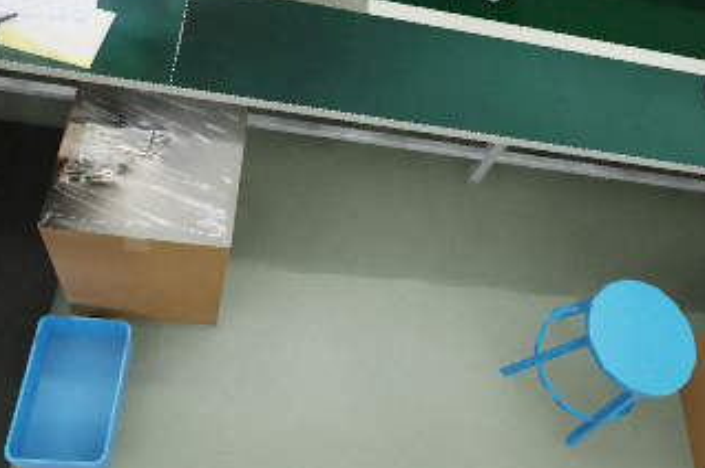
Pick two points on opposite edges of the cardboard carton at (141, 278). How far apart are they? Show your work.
Actual span ≈ 38.2 cm
Endpoints: (55, 269), (222, 288)
Span in pixels = √((222 - 55)² + (288 - 269)²) = 168 px
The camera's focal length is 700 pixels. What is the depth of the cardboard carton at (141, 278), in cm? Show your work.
Distance from the camera = focal length · actual span / span in pixels = 700 · 38.2 / 168 = 159.2 cm
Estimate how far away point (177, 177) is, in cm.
153.7
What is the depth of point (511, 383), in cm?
210.3
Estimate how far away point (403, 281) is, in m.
2.18
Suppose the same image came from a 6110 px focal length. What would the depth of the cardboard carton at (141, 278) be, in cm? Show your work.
Distance from the camera = focal length · actual span / span in pixels = 6110 · 38.2 / 168 = 1389.3 cm
